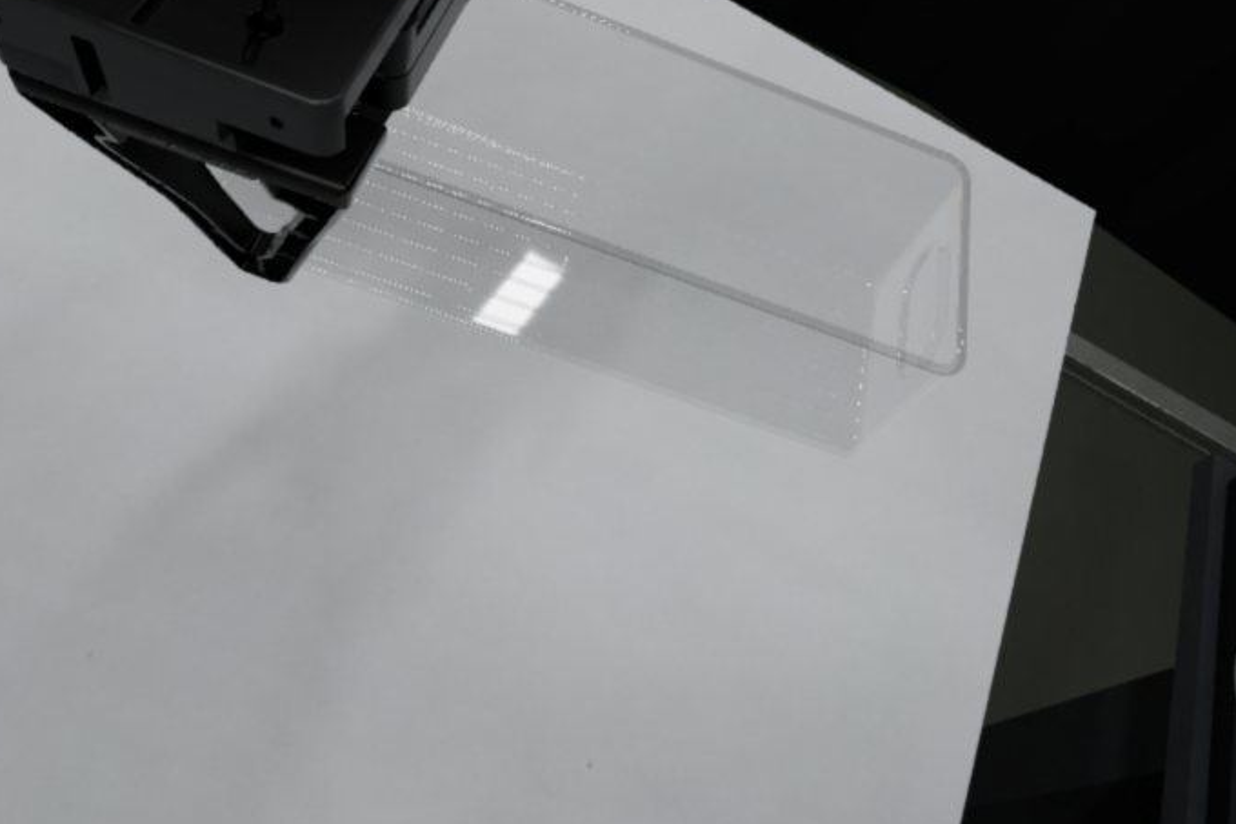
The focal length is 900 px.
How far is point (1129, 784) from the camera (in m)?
0.37
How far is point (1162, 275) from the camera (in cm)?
156.3
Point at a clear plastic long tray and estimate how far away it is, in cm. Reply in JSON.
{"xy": [702, 268], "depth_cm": 36.8}
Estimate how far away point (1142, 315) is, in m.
1.49
